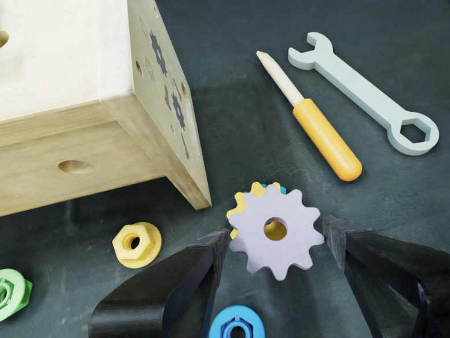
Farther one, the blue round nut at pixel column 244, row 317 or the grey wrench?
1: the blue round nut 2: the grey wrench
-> 2
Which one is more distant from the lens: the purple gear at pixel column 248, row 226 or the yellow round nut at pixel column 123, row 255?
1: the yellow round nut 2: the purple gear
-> 1
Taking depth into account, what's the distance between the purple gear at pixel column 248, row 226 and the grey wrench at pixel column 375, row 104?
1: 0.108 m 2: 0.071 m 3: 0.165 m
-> 3
